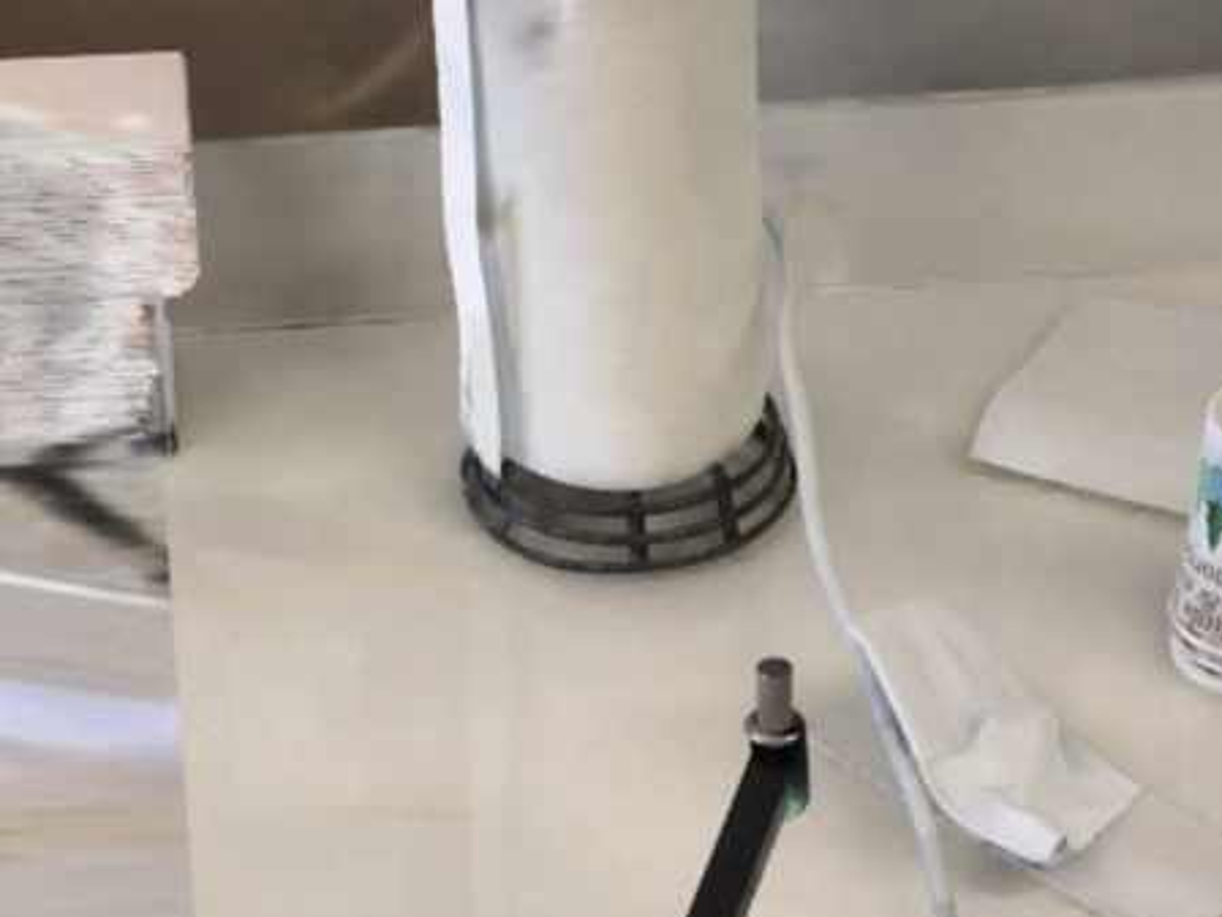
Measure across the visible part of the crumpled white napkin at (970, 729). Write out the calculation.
Actual span ≈ 14.9 cm
Endpoints: (854, 616), (1088, 843)
Apparent span = sqrt((1088 - 854)^2 + (843 - 616)^2) = 326 px
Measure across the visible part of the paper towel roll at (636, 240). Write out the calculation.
Actual span ≈ 15.0 cm
Endpoints: (449, 248), (761, 236)
Apparent span = sqrt((761 - 449)^2 + (248 - 236)^2) = 312 px
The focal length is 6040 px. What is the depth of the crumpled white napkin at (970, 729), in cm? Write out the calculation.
Depth = focal length * actual span / apparent span = 6040 * 14.9 / 326 = 276.1 cm
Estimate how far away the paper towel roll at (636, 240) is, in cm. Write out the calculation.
Depth = focal length * actual span / apparent span = 6040 * 15.0 / 312 = 290.4 cm
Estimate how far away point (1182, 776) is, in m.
2.826
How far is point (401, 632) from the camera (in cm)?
291.7
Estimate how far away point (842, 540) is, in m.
2.982
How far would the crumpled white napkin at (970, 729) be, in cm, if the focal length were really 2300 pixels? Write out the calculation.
Depth = focal length * actual span / apparent span = 2300 * 14.9 / 326 = 105.1 cm
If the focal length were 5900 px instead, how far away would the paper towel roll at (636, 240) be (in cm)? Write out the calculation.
Depth = focal length * actual span / apparent span = 5900 * 15.0 / 312 = 283.7 cm
